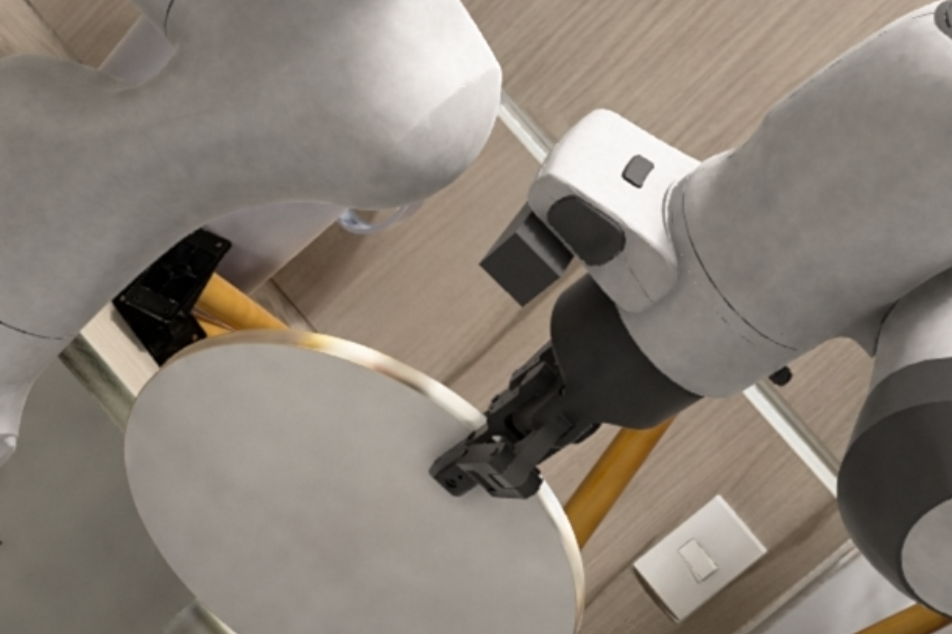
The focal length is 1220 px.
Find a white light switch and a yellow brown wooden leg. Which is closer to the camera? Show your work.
White light switch: at (664, 566), depth ≈ 129.4 cm
Yellow brown wooden leg: at (907, 626), depth ≈ 90.8 cm
Comparison: 90.8 < 129.4
Closer to the camera: yellow brown wooden leg
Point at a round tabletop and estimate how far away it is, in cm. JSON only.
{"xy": [313, 477], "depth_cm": 66.3}
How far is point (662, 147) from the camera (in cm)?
51.1
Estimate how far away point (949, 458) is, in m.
0.38
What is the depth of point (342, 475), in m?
0.65
